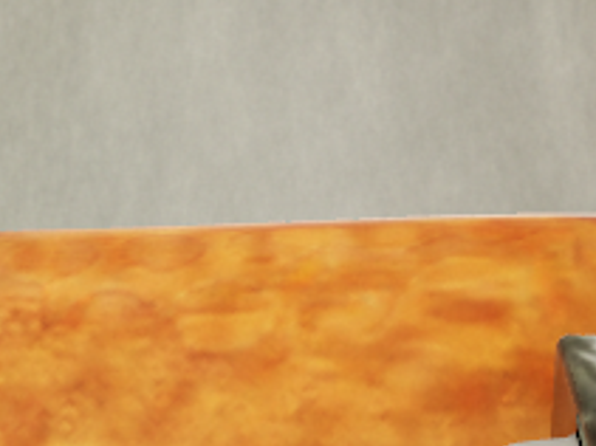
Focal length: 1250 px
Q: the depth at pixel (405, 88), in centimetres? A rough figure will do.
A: About 123 centimetres.
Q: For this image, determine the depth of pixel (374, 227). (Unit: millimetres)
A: Roughly 192 millimetres from the viewpoint.
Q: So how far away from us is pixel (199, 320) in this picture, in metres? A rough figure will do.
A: It's about 0.18 metres away.
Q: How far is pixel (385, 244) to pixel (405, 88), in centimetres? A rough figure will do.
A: Approximately 105 centimetres.
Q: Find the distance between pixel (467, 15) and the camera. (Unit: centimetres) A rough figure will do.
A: Pixel (467, 15) sits about 125 centimetres away.
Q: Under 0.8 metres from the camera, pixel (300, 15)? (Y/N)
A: N.
